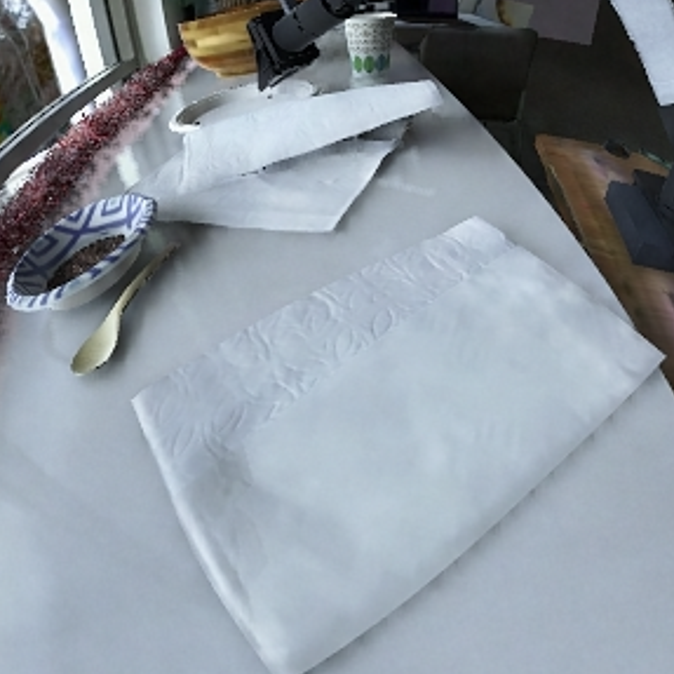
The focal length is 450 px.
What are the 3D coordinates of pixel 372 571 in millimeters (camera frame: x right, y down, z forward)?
(12, 98, 169)

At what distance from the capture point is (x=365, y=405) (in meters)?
0.229

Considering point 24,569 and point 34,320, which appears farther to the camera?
point 34,320

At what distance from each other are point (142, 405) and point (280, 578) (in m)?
0.136

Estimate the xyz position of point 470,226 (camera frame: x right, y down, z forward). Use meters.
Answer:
(0.097, -0.087, 0.326)

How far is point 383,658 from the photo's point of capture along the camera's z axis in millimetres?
144

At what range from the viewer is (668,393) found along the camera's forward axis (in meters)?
0.212

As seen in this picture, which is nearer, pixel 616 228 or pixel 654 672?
pixel 654 672

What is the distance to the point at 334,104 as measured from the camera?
0.445 meters

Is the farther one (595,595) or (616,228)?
(616,228)

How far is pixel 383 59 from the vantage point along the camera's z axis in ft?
2.197

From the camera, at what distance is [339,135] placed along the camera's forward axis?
43.4cm

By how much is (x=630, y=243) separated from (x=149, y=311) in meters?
0.448

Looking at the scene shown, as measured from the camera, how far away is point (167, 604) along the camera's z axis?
17.1cm

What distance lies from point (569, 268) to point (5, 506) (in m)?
0.415

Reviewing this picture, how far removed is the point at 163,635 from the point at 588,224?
52.3 centimetres

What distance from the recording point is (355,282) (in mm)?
298

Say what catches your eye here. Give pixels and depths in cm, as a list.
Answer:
- white patterned paper cup (367, 55): 65.7 cm
- pale yellow spoon (92, 353): 29.0 cm
- white folded paper towel (219, 172): 44.7 cm
